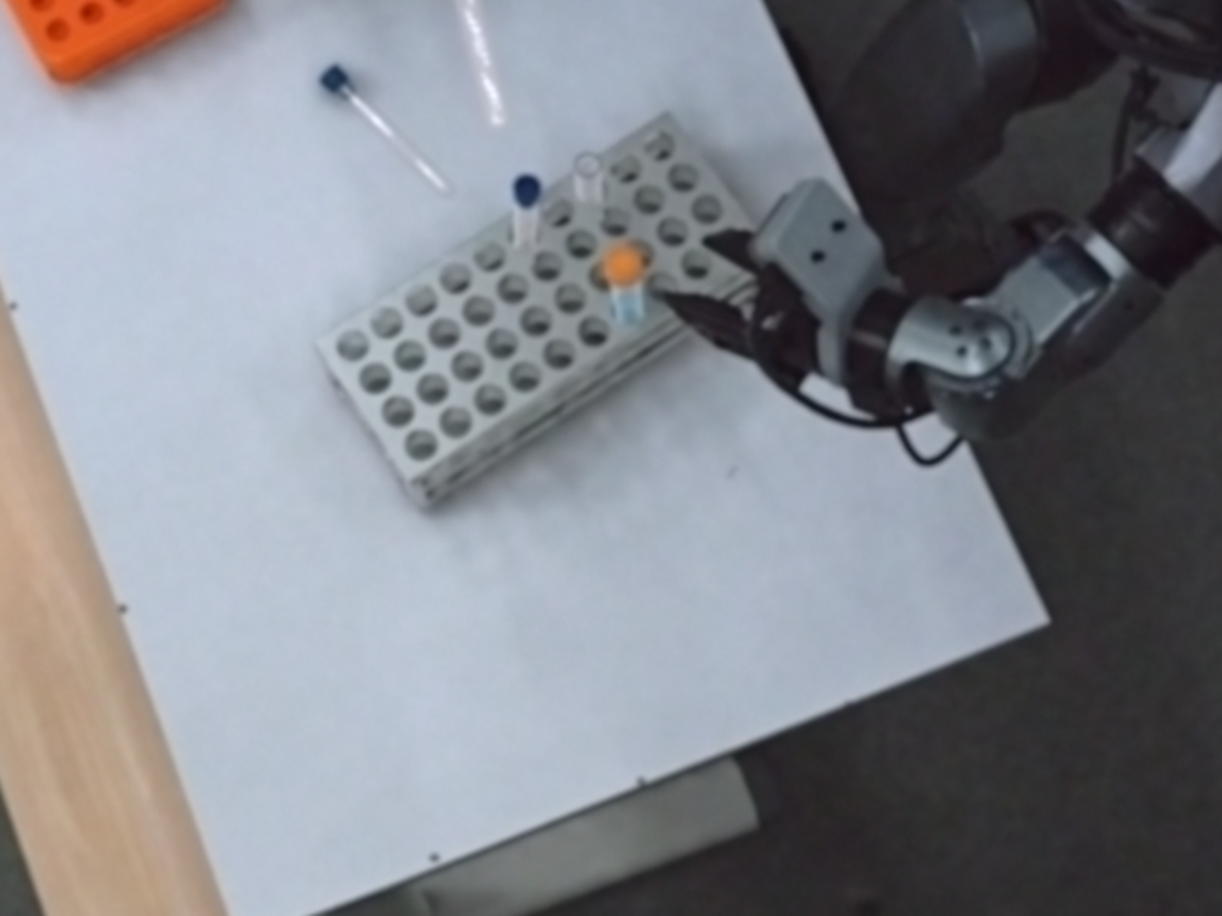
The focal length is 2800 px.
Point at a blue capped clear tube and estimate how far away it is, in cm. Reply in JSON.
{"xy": [399, 148], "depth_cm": 168.1}
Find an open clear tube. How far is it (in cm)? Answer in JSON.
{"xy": [490, 102], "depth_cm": 168.1}
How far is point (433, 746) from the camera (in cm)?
159.5
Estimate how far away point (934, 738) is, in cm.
224.1
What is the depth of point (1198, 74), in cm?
132.1
